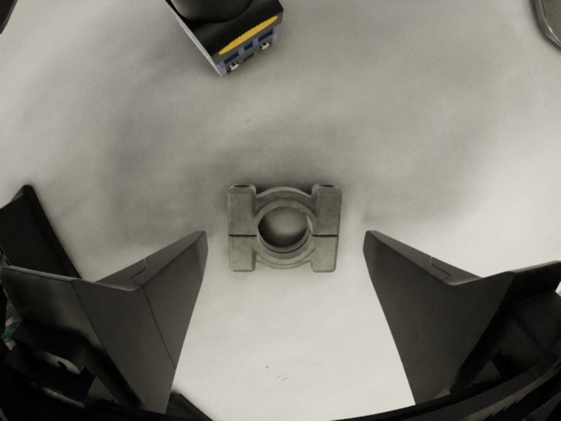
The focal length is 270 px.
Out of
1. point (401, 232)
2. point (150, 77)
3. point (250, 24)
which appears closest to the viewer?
point (250, 24)

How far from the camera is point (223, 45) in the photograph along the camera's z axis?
7.2cm

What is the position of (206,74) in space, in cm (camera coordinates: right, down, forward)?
(-3.4, -6.2, 10.7)

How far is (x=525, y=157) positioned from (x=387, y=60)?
4.82 inches

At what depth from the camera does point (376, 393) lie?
0.164 meters

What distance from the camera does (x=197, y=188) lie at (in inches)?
4.71

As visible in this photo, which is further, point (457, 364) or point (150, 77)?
point (150, 77)

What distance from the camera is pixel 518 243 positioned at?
142mm

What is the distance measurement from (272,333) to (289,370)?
35mm

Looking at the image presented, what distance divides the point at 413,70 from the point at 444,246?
10.0 centimetres

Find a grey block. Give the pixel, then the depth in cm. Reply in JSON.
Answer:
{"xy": [244, 242], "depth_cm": 11.1}

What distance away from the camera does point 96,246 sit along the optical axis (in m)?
0.123

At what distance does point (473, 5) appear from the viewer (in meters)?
0.101

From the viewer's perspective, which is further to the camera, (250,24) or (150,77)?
(150,77)

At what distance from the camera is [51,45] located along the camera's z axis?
0.093 meters

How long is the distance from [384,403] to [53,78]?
32.5cm

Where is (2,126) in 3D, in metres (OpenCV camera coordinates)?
(-0.182, -0.055, 0.100)

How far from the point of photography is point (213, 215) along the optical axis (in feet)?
0.404
